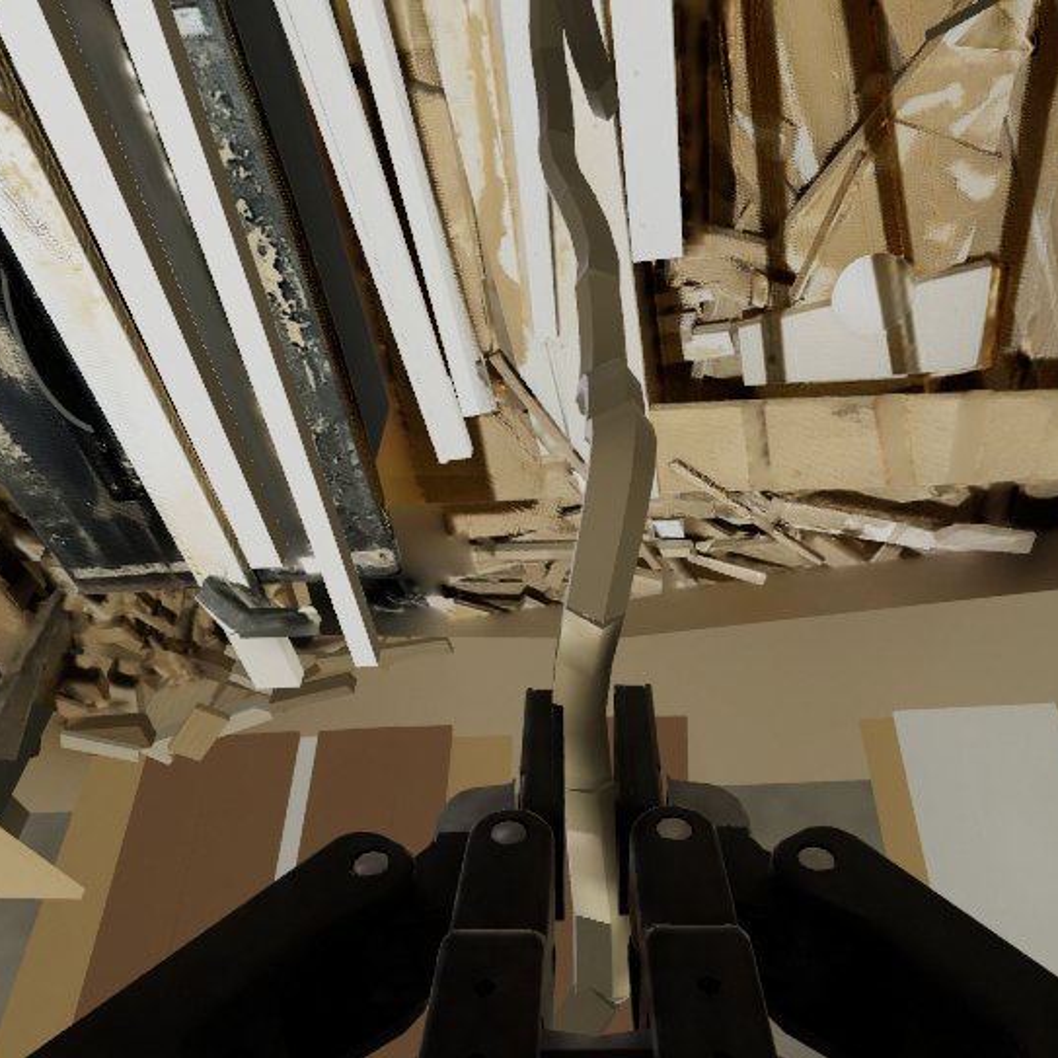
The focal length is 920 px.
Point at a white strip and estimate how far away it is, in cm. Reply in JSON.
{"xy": [351, 119], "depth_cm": 79.1}
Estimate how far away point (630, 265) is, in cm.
88.7
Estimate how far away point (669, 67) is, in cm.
75.7
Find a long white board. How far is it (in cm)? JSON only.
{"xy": [125, 386], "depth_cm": 71.9}
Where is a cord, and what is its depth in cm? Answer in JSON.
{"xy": [575, 669], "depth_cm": 15.4}
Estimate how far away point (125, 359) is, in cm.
70.1
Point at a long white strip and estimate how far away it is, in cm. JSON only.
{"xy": [110, 195], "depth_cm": 60.2}
